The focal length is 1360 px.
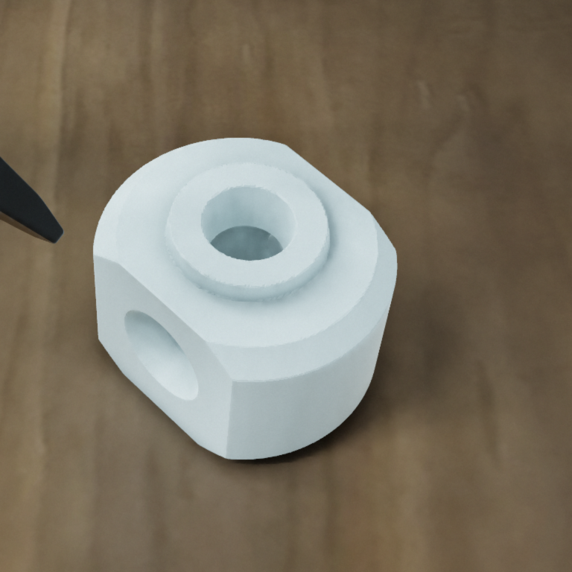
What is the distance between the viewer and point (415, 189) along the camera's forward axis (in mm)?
514

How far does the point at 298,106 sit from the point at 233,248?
100 mm

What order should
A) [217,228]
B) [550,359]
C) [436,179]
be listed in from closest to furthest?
[217,228]
[550,359]
[436,179]

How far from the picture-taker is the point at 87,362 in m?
0.459

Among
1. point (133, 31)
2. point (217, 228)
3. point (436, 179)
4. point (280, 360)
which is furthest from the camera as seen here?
point (133, 31)

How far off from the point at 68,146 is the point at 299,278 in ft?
0.493

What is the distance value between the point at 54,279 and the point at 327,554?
138mm

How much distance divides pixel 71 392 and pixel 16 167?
10.1 centimetres

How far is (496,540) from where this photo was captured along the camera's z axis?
43.2 cm

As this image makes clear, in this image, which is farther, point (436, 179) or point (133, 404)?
point (436, 179)

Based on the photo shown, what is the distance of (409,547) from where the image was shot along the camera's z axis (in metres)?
0.428

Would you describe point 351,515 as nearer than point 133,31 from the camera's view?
Yes

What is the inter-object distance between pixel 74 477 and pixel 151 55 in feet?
0.624

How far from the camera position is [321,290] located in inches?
15.95

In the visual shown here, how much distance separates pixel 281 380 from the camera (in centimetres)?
39.6

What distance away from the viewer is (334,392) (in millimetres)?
419

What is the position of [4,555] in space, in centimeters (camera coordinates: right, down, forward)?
(-8.6, 8.2, 41.6)

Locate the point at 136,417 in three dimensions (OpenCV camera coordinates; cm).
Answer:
(-4.9, 4.3, 44.8)

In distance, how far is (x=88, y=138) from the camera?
0.517m

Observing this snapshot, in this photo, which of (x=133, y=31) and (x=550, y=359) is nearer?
(x=550, y=359)

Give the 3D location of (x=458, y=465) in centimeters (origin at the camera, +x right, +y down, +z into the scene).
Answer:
(5.7, 5.9, 44.6)

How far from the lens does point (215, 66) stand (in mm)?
544

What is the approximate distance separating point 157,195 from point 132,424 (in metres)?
0.078
